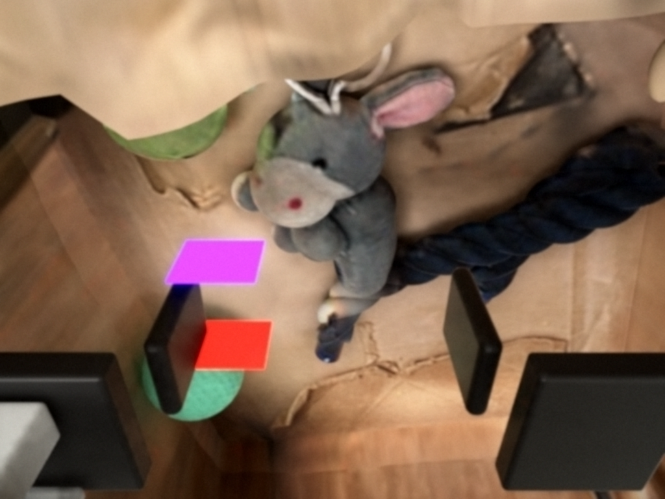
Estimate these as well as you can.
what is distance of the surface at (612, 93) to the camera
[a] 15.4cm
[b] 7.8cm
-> a
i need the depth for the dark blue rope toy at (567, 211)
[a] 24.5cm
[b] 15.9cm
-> b
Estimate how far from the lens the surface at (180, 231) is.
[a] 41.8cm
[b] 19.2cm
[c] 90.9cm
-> b
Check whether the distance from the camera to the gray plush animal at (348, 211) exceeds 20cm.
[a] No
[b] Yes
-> a
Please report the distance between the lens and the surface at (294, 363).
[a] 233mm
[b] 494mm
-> a
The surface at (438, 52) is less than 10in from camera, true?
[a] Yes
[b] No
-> a
